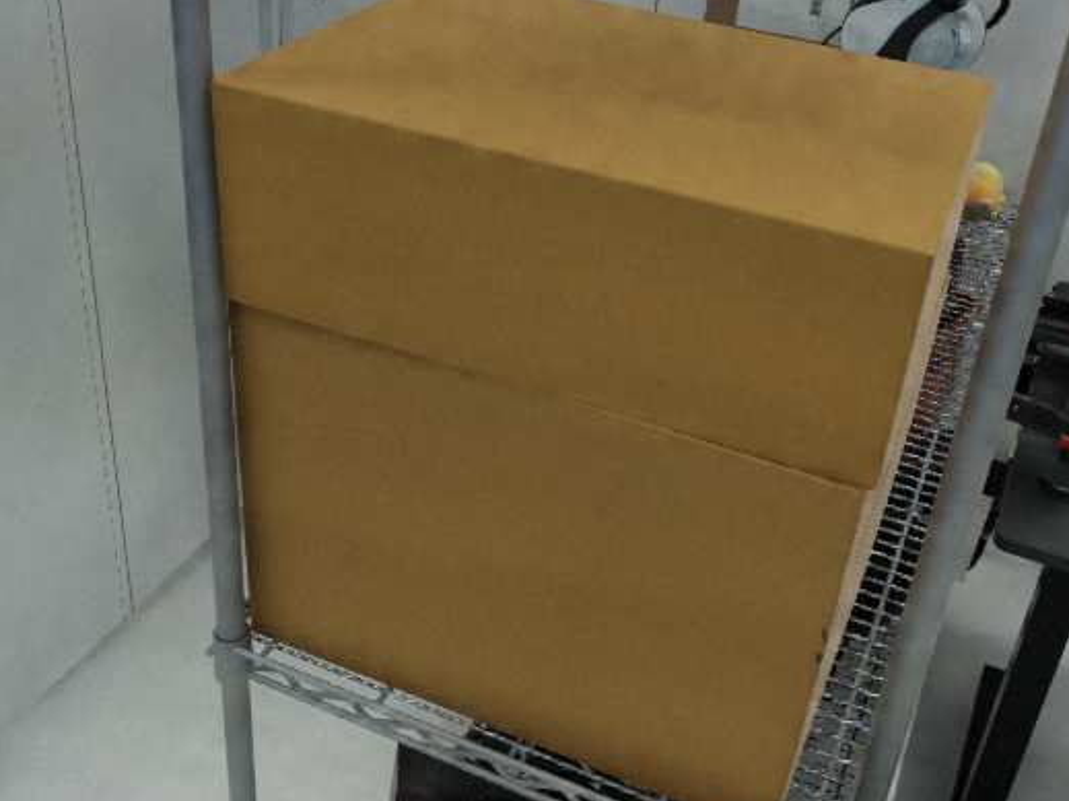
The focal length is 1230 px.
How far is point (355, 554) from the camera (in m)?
0.91
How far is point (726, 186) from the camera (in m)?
0.69
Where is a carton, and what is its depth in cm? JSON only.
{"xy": [538, 213], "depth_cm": 71.2}
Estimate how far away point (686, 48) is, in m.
0.89
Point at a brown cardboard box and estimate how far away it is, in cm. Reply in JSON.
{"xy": [726, 641], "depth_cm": 80.5}
